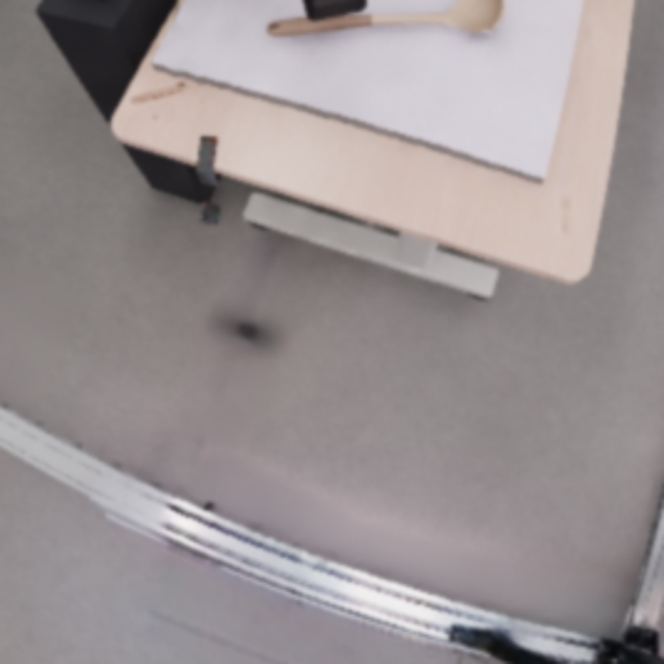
Q: is the brown-handled ladle @ (x=481, y=6) closer than 300 millimeters to the camera
Write 1 for yes and 0 for no.
A: 0
Q: is point (x=95, y=35) closer than 1700 millimeters to the camera
Write 1 for yes and 0 for no.
A: 1
Q: is point (x=13, y=447) closer than 880 millimeters to the camera
Write 1 for yes and 0 for no.
A: 0
Q: is point (x=402, y=33) closer than 300 millimeters to the camera
Write 1 for yes and 0 for no.
A: 0
Q: is point (x=474, y=43) closer than 600 millimeters to the camera
Write 1 for yes and 0 for no.
A: 0
Q: is point (x=149, y=6) closer than 470 millimeters to the camera
Write 1 for yes and 0 for no.
A: 0
Q: I want to know how far point (x=286, y=97) is from the camera. (Unit: mm)
A: Roughly 724 millimeters
Q: What depth would a depth sensor at the camera report for point (x=87, y=479) (mm)?
A: Roughly 1254 millimeters
